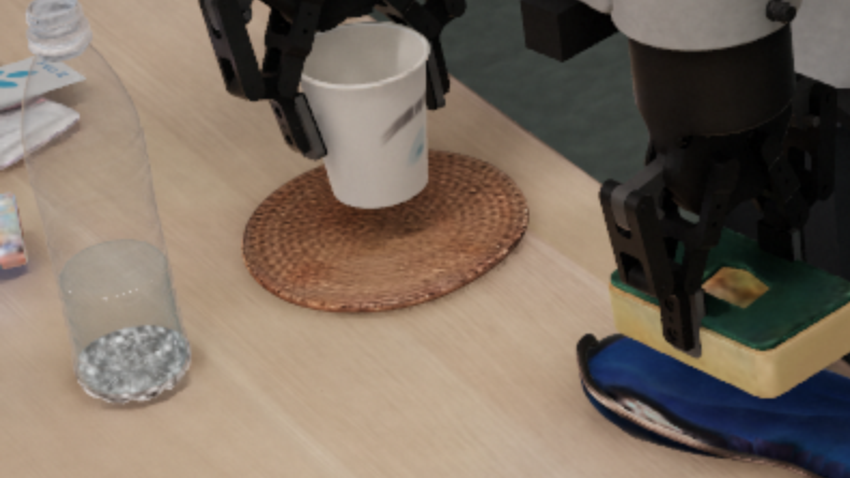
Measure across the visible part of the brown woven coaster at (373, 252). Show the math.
True span: about 15.7 cm
Edges: (241, 254), (528, 212)
Apparent span = sqrt((528 - 241)^2 + (254 - 212)^2) = 290 px
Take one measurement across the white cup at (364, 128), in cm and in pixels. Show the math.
True span: about 10.1 cm
Edges: (363, 208), (366, 21)
Apparent span = sqrt((366 - 363)^2 + (208 - 21)^2) = 187 px
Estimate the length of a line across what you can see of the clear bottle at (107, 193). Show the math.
True span: about 5.8 cm
Edges: (38, 210), (152, 183)
Apparent span = sqrt((152 - 38)^2 + (210 - 183)^2) = 117 px
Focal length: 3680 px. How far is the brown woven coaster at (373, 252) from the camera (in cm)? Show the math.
Distance from the camera = focal length * true span / apparent span = 3680 * 15.7 / 290 = 199.2 cm
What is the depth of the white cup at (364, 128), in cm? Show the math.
Distance from the camera = focal length * true span / apparent span = 3680 * 10.1 / 187 = 198.8 cm
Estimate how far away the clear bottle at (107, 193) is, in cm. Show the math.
Distance from the camera = focal length * true span / apparent span = 3680 * 5.8 / 117 = 182.4 cm
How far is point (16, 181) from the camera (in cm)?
208.6
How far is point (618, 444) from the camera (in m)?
1.820
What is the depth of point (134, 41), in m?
2.207
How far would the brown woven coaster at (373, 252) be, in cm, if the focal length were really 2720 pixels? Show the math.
Distance from the camera = focal length * true span / apparent span = 2720 * 15.7 / 290 = 147.3 cm
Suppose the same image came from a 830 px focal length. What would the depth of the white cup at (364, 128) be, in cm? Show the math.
Distance from the camera = focal length * true span / apparent span = 830 * 10.1 / 187 = 44.8 cm
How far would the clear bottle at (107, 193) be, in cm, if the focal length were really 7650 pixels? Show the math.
Distance from the camera = focal length * true span / apparent span = 7650 * 5.8 / 117 = 379.2 cm
